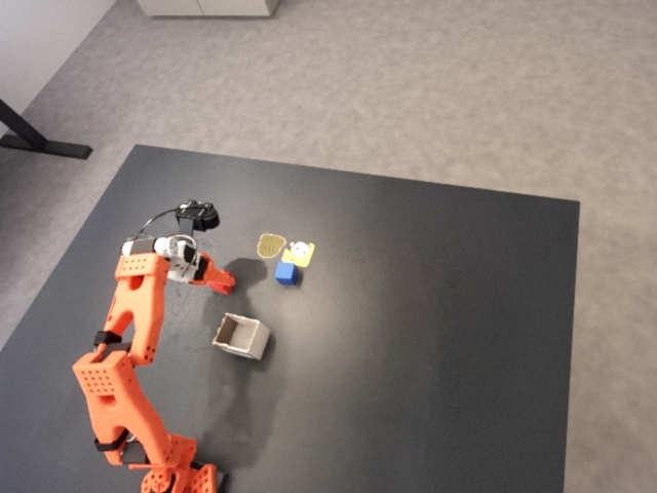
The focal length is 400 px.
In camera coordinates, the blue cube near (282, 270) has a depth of 2.1 feet.
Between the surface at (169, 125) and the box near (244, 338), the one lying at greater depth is the surface at (169, 125).
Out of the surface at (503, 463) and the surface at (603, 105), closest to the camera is the surface at (503, 463).
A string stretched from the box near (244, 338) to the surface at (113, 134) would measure 6.4 feet.
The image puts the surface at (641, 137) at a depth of 4.9 feet.
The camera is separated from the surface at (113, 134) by 7.0 feet.
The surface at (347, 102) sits 6.2 feet from the camera.
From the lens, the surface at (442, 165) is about 5.3 feet away.
